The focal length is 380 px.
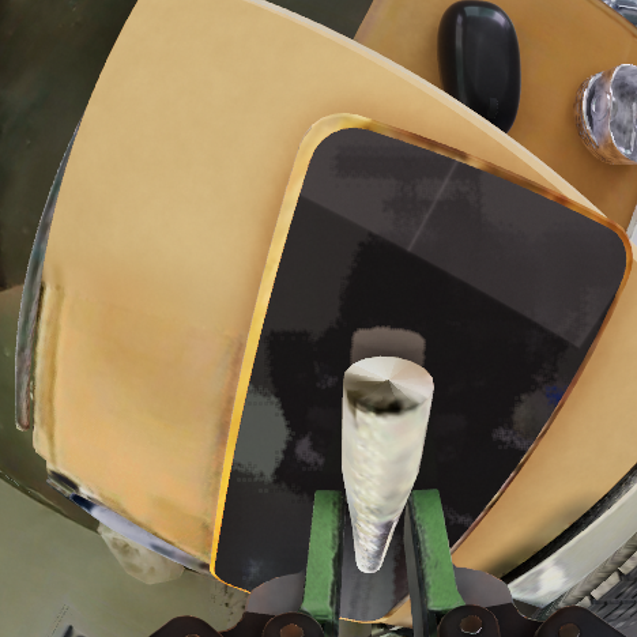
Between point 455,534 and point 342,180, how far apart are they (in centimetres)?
10.8

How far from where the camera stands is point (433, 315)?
0.257 feet

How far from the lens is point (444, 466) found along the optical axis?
0.09 m

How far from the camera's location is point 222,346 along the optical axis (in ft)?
0.32

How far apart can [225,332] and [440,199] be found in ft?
0.20

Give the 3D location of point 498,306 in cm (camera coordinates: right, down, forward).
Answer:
(3.9, -0.2, 7.5)

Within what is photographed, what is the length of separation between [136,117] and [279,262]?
0.06 meters

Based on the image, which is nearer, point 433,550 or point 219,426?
point 433,550

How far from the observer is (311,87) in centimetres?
7.3

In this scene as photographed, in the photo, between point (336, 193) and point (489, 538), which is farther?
point (489, 538)

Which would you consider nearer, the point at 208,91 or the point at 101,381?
the point at 208,91

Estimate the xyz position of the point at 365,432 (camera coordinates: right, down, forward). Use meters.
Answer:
(0.009, 0.022, 0.070)

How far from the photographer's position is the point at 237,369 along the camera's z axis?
3.96 inches

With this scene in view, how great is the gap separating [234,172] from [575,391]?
0.348 feet

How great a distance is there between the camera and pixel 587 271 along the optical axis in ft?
0.23

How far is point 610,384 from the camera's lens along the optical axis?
85mm

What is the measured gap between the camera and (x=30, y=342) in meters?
0.12
